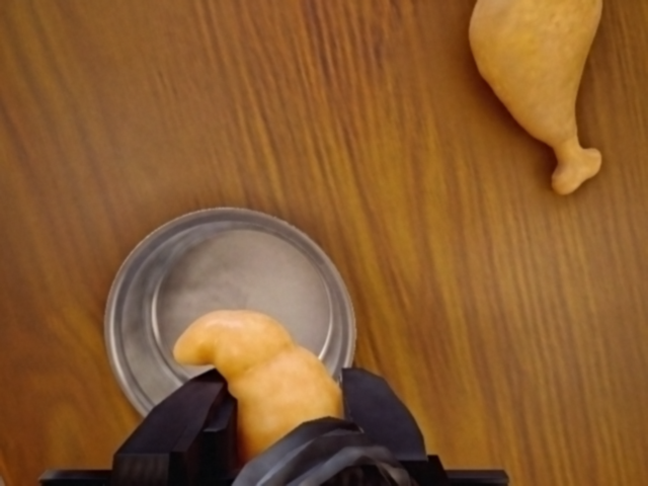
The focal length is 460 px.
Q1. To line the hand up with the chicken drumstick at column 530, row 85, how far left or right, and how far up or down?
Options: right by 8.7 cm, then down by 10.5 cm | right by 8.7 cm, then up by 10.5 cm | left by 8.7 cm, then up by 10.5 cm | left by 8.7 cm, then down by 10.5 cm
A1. right by 8.7 cm, then up by 10.5 cm

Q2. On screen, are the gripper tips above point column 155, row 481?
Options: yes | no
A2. yes

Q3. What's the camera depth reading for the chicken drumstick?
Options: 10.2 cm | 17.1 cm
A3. 17.1 cm

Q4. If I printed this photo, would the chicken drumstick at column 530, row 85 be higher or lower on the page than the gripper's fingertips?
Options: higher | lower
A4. higher

